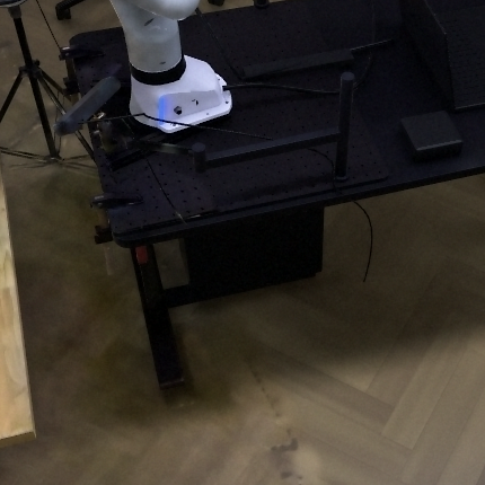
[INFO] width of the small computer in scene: 0.12 m.
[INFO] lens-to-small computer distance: 2.06 m.
